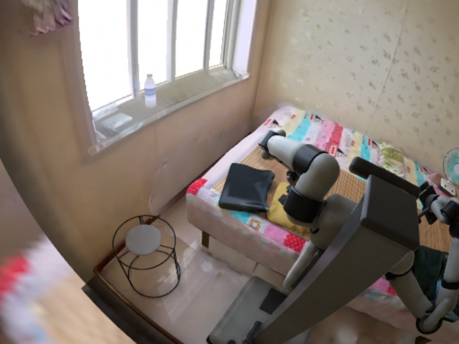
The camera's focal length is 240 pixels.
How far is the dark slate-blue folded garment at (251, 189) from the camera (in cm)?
128.2
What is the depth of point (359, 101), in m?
1.87
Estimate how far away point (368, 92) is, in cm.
178.5
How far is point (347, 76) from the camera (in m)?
1.82
